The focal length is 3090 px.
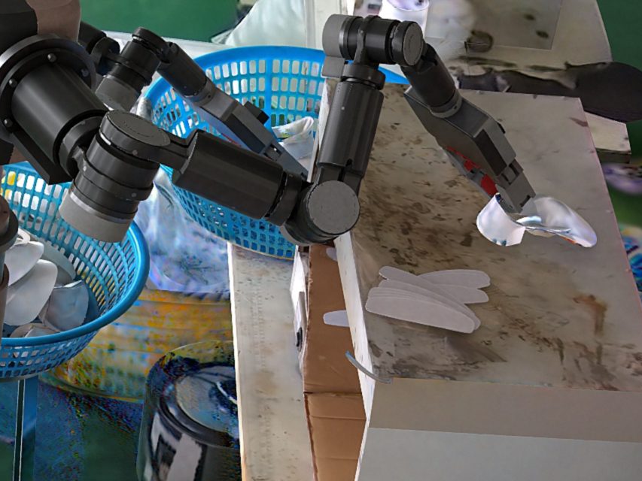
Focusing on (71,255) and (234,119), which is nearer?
(234,119)

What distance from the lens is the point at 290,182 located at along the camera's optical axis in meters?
4.029

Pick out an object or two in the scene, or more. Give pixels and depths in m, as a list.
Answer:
- pale flat strip (391, 273): 4.223 m
- blue mesh basket (255, 51): 5.201 m

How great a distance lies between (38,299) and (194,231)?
2.191 ft

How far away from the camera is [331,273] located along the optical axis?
4730 mm

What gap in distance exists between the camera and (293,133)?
205.41 inches

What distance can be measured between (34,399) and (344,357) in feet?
2.296

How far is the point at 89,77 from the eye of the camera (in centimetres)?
418.7

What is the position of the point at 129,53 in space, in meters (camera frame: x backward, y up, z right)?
(-4.625, 0.280, -0.287)

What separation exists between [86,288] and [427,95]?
1.192 metres

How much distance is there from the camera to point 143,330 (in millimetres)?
5618

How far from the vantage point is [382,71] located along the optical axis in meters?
5.210

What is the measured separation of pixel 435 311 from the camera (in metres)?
4.168

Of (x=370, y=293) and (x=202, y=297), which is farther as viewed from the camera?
(x=202, y=297)

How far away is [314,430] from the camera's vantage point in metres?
4.411

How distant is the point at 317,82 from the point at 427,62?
1186 millimetres

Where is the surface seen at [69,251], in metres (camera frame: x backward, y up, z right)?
(-5.201, -0.018, -0.423)

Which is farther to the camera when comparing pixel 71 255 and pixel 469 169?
pixel 71 255
